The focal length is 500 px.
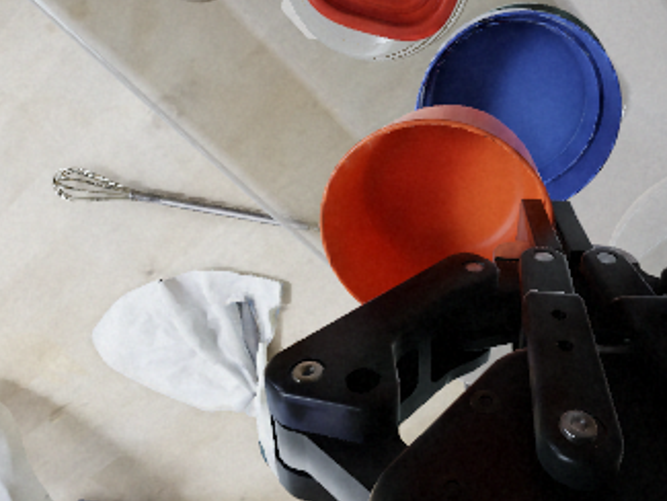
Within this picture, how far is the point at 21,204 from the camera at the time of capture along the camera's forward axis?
0.41 meters

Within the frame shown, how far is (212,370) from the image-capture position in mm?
450

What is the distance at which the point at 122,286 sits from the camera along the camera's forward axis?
429 mm

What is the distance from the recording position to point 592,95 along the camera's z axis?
253 millimetres

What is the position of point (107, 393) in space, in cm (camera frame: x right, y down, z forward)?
(-17.0, 11.5, 49.1)

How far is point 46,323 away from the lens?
1.519ft

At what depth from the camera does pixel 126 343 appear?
0.45 m

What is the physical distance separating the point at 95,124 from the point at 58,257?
115mm

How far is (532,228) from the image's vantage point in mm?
133

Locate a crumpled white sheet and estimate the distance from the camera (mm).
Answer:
(212, 366), 448 mm

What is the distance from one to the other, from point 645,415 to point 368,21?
183 millimetres

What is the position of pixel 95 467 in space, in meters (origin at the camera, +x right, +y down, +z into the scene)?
(-0.197, 0.195, 0.545)

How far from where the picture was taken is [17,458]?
47.6cm
